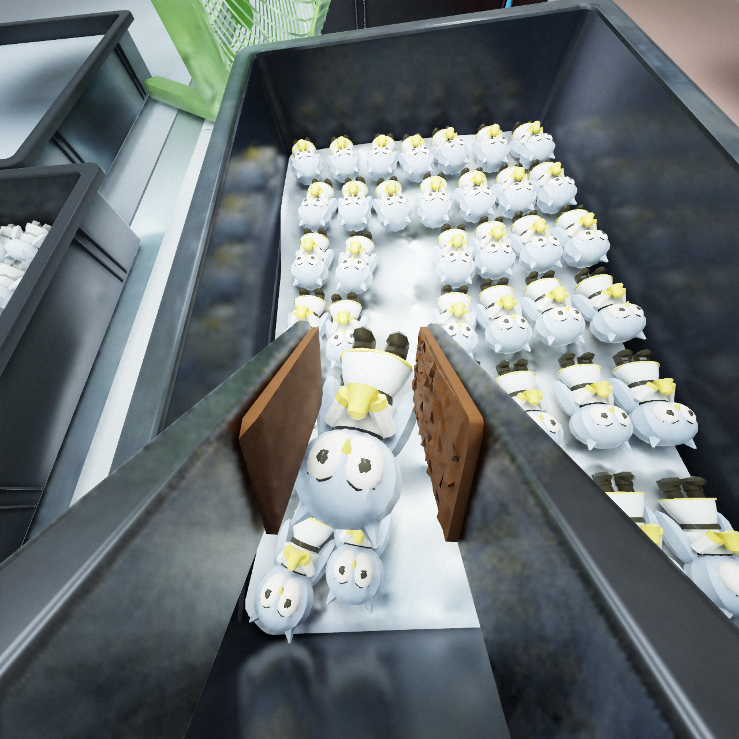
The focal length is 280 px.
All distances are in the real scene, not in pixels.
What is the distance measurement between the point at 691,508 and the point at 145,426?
0.857 feet

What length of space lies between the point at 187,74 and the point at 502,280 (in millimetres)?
835

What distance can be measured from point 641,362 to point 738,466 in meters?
0.068

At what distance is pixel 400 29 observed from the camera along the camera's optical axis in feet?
0.767

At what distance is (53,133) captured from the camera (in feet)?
1.223

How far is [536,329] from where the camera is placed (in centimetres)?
19.6

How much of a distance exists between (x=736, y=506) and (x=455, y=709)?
7.25 inches

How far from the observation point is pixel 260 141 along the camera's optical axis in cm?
23.8

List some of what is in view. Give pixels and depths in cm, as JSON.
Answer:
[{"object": "figurine", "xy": [362, 490], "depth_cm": 6.6}, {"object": "green fan", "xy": [209, 77], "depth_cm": 42.0}]

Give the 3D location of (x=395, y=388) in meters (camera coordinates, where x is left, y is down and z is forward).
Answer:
(-0.008, 0.006, 0.088)

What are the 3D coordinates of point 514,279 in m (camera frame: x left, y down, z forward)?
(-0.119, -0.074, 0.230)

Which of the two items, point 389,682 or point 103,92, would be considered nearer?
point 389,682

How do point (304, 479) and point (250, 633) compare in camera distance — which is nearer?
point (304, 479)

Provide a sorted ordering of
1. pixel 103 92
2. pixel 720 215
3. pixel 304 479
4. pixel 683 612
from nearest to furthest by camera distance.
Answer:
pixel 683 612, pixel 304 479, pixel 720 215, pixel 103 92

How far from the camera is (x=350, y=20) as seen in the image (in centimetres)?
51.2

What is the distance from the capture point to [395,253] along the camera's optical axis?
246 mm

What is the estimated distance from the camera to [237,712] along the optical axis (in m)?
0.097

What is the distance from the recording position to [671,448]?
0.172 metres
